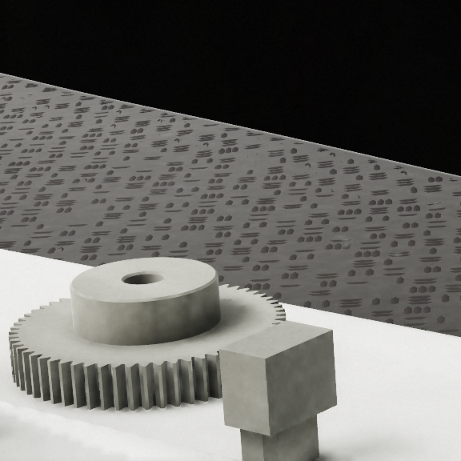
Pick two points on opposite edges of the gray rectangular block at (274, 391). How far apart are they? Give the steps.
Real size ≈ 2.4 cm
Opposite edges: (222, 395), (336, 388)
Size in the image = √((336 - 222)² + (395 - 388)²) = 114 px
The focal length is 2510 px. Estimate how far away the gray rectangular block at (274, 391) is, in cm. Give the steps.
Depth = focal length · real size / size in the image = 2510 · 2.4 / 114 = 52.8 cm
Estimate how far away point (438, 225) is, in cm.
68.9
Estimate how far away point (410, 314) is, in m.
0.615
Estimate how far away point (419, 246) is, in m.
0.671
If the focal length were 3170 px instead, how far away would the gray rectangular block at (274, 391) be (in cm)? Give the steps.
Depth = focal length · real size / size in the image = 3170 · 2.4 / 114 = 66.7 cm
